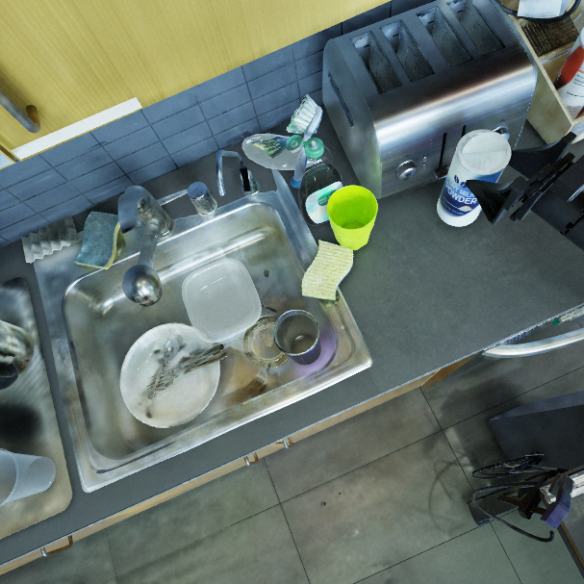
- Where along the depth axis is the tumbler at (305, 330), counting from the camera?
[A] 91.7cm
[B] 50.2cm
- A
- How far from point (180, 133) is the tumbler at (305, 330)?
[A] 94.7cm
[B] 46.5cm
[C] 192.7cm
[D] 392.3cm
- B
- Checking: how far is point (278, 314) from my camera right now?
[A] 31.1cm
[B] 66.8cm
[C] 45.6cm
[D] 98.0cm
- D
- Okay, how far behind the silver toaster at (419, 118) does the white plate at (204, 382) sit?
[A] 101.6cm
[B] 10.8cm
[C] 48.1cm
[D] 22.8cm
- D
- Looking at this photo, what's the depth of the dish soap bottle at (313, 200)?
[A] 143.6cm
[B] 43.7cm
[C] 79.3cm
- C
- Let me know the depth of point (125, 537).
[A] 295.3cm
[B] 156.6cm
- B
